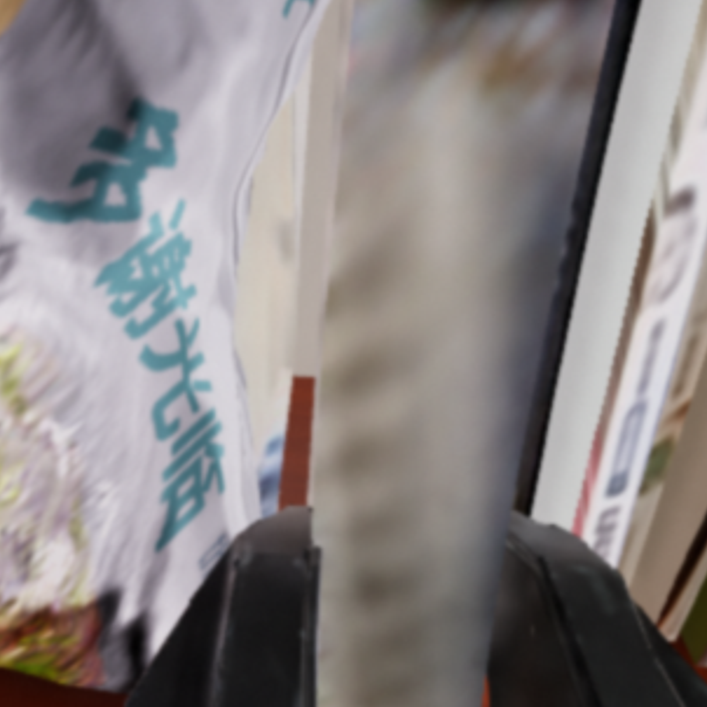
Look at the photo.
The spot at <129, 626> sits 262 millimeters from the camera.
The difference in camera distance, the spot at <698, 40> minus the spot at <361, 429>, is 151 millimeters.
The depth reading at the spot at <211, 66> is 185 millimeters.
